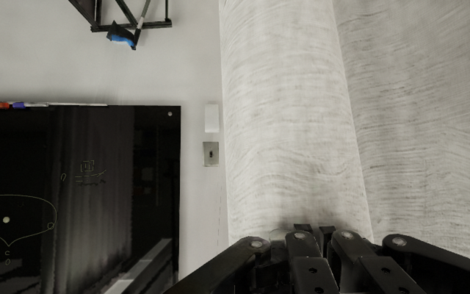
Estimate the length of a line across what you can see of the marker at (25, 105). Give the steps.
Physical span ≈ 14.3 cm
Endpoints: (12, 105), (48, 105)
Apparent span = 48 - 12 = 36 px
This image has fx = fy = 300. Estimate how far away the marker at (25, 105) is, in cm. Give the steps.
Distance from the camera = focal length × physical span / apparent span = 300 × 14.3 / 36 = 119.2 cm
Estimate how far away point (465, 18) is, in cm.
20.5
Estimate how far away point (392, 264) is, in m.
0.094
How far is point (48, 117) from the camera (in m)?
1.230
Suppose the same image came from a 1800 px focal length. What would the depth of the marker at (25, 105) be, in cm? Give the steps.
Distance from the camera = focal length × physical span / apparent span = 1800 × 14.3 / 36 = 715.0 cm
